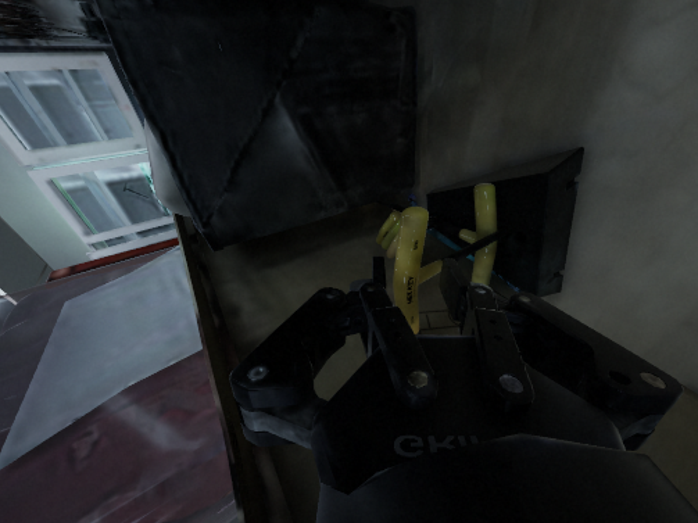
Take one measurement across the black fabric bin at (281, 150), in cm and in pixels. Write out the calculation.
Actual size ≈ 32.5 cm
Edge pixels: (138, 107), (417, 21)
Apparent size = sqrt((417 - 138)^2 + (107 - 21)^2) = 292 px
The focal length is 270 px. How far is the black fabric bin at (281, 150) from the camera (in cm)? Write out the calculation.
Distance from the camera = focal length * actual size / apparent size = 270 * 32.5 / 292 = 30.1 cm
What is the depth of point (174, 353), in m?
0.307
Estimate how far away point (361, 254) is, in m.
0.399
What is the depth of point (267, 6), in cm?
26.9
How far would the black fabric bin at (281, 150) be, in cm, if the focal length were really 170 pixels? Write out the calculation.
Distance from the camera = focal length * actual size / apparent size = 170 * 32.5 / 292 = 18.9 cm
